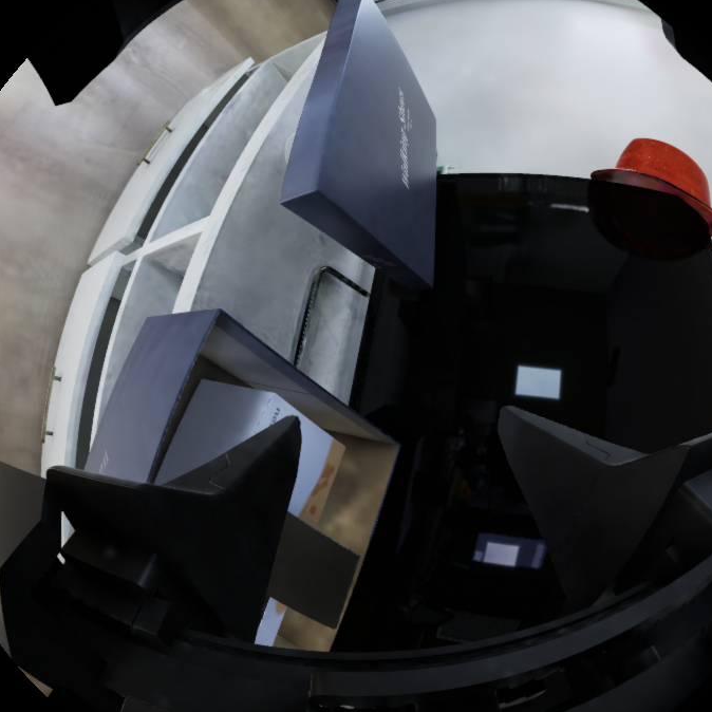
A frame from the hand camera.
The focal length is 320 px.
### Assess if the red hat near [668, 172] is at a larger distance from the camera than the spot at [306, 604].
Yep

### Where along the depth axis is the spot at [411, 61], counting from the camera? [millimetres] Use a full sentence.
The camera is separated from the spot at [411, 61] by 963 mm.

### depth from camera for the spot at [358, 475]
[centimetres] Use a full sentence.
The camera is separated from the spot at [358, 475] by 36.9 cm.

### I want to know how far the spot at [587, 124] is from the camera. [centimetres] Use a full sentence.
The spot at [587, 124] is at a depth of 57.6 cm.

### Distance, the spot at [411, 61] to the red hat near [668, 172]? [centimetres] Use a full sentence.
A straight line from the spot at [411, 61] to the red hat near [668, 172] would be 127.6 cm long.

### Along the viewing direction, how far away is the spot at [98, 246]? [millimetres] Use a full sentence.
Measured from the camera, the spot at [98, 246] is 459 mm away.

